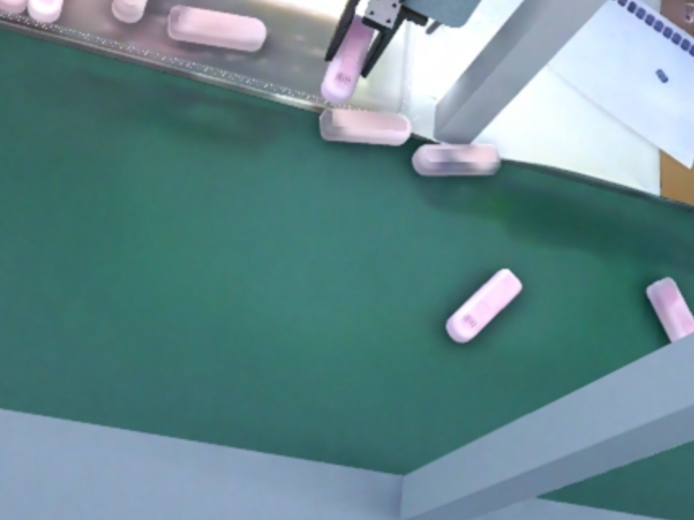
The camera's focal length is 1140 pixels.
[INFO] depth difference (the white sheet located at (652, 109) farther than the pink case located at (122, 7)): 20.5 cm
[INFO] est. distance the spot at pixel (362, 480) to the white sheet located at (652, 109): 57.9 cm
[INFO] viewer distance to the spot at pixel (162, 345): 104.8 cm
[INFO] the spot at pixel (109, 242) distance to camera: 106.6 cm
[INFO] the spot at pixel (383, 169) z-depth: 118.9 cm
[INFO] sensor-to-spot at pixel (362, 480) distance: 105.1 cm
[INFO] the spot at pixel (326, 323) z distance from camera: 110.8 cm
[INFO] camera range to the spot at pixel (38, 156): 107.3 cm
